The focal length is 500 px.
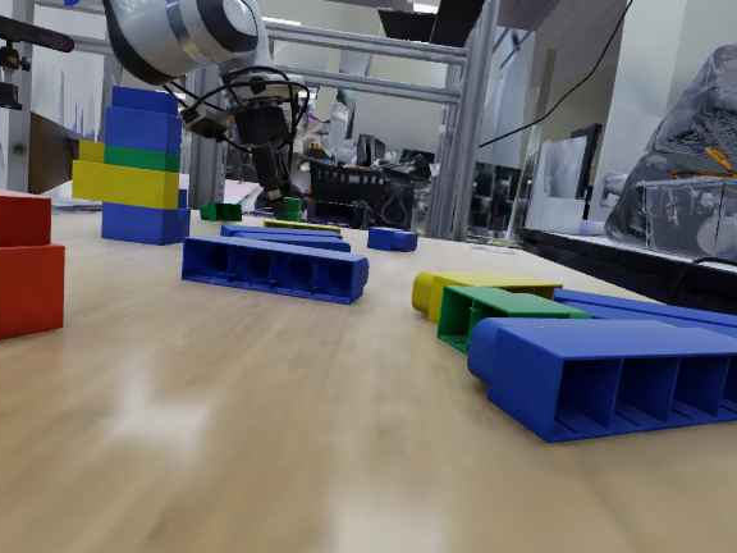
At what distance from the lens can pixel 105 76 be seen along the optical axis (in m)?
1.893

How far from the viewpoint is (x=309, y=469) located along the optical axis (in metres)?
0.140

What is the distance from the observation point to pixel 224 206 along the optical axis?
921 mm

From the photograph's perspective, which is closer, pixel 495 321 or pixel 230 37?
pixel 495 321

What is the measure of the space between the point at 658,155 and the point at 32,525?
3.593 ft

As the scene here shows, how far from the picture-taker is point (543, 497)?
0.444 feet

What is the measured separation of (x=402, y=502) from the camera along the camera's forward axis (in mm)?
128

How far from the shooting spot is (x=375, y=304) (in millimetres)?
366

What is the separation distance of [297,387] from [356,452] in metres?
0.053

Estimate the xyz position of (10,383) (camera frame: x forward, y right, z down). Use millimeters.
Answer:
(178, -119, 36)

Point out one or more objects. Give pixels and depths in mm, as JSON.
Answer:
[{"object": "long blue building block", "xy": [525, 380], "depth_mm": 178}, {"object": "yellow building block", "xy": [136, 179], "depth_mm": 526}, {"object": "green building block", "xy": [214, 214], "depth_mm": 892}]

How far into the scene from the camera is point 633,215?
0.990 meters

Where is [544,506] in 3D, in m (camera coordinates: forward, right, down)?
(0.131, 0.048, 0.062)

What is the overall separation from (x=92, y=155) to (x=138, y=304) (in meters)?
0.306

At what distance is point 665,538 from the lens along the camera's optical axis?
4.77 inches

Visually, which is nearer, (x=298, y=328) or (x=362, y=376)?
(x=362, y=376)

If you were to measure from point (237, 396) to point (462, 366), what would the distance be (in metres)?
0.110

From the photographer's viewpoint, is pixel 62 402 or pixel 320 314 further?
pixel 320 314
